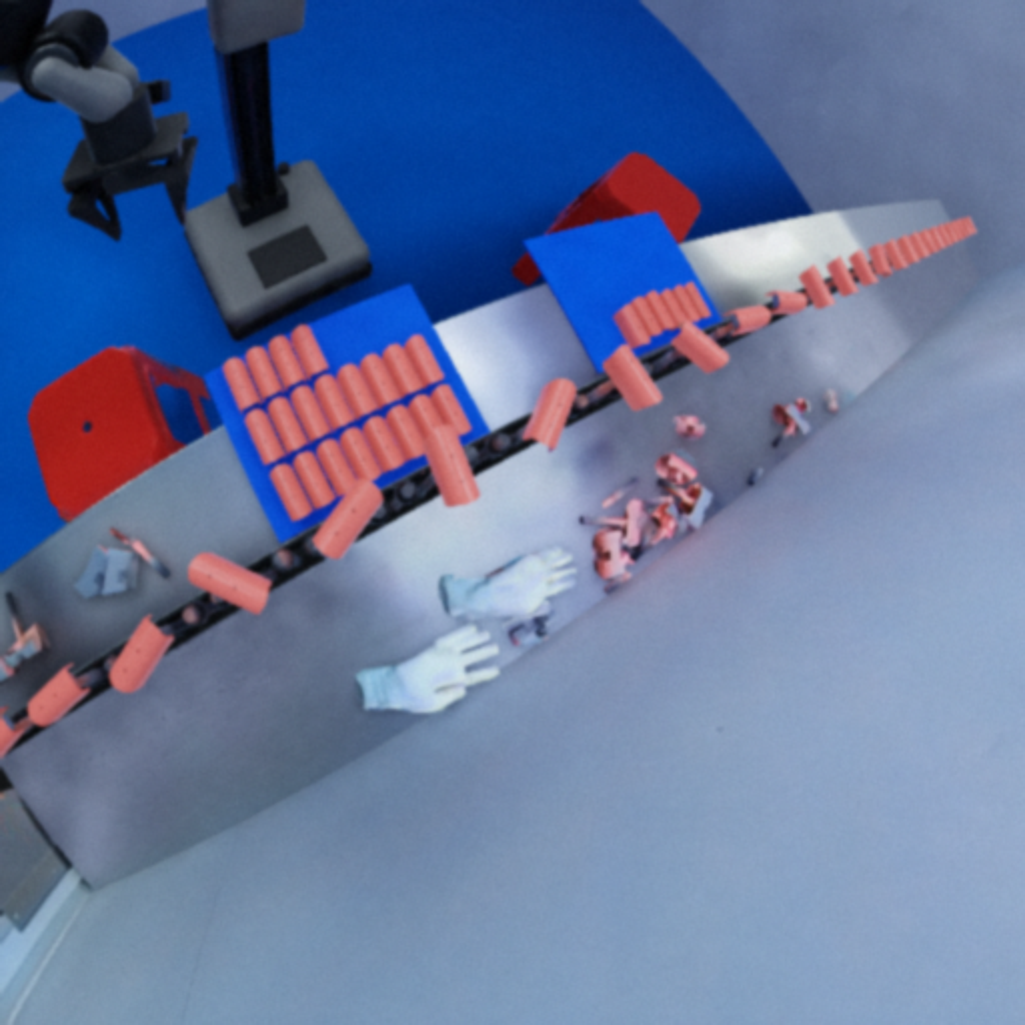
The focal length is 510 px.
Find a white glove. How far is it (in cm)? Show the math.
Location: (517, 587)
Opposite edges: (442, 606), (576, 569)
Apparent span = √((576 − 442)² + (606 − 569)²) = 139 px
Real span ≈ 20.0 cm
Depth = focal length × real span / apparent span = 510 × 20.0 / 139 = 73.4 cm
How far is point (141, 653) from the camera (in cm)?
35.7
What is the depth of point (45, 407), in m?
0.737
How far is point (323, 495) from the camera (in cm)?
62.5
